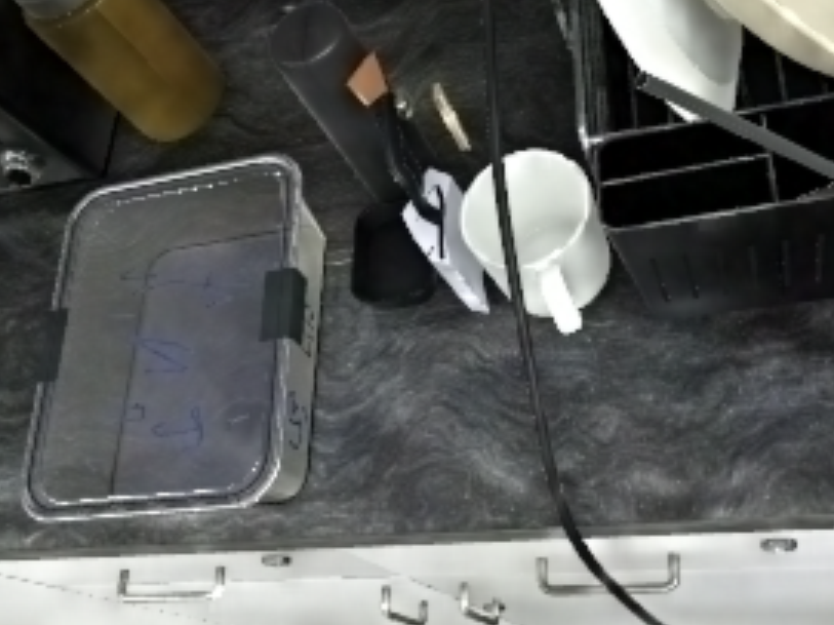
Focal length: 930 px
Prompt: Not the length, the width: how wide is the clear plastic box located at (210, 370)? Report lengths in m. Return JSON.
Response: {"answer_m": 0.209}

